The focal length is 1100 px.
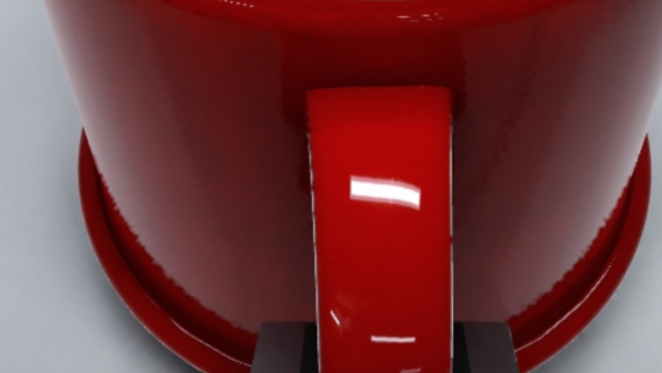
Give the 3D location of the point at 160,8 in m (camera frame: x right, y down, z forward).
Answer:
(-0.015, -0.016, 0.098)

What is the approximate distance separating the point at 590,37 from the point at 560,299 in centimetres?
6.4

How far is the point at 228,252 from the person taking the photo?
13.3cm

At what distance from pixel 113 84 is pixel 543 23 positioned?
46 mm

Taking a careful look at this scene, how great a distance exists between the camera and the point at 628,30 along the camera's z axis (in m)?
0.106

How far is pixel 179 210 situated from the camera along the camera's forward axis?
0.427ft

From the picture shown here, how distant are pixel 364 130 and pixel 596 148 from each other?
37mm

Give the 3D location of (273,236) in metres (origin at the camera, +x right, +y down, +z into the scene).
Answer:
(-0.006, 0.006, 0.125)

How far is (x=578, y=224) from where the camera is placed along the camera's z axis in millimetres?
138

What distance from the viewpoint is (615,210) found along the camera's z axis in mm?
153

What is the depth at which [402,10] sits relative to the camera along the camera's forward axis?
9.2 centimetres

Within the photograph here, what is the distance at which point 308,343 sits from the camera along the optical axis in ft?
0.375

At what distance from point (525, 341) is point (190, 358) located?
0.156 ft

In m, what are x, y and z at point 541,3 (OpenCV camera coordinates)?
(0.018, -0.016, 0.094)

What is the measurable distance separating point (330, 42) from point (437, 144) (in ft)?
0.044

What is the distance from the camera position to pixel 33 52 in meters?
0.204

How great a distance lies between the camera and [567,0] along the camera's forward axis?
0.312ft
